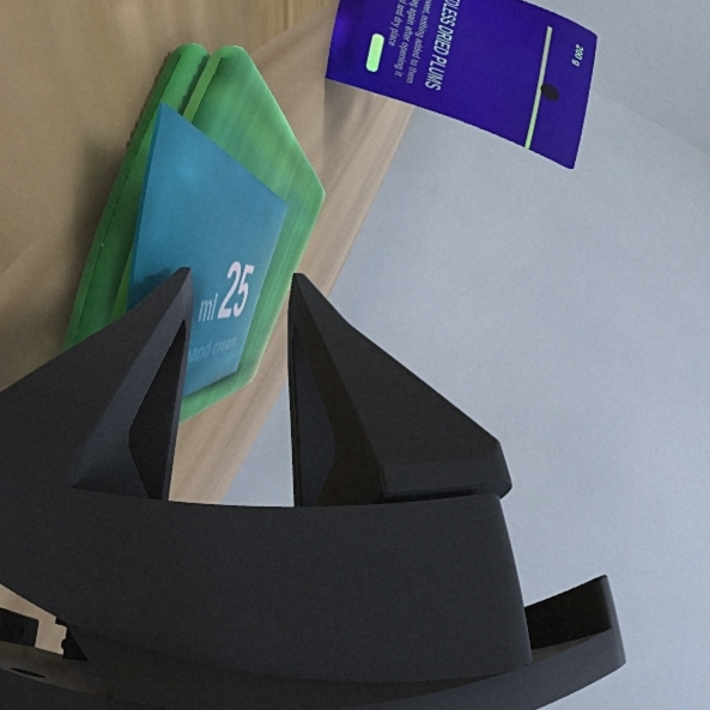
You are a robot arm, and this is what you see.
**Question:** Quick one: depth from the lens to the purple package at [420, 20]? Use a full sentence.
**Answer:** The purple package at [420, 20] is at a depth of 23.2 cm.

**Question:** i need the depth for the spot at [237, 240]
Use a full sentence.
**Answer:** The distance between the lens and the spot at [237, 240] is 14.3 cm.

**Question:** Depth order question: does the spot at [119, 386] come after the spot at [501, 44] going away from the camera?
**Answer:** no

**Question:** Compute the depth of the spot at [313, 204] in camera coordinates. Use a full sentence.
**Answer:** The range from the camera to the spot at [313, 204] is 23.5 cm.

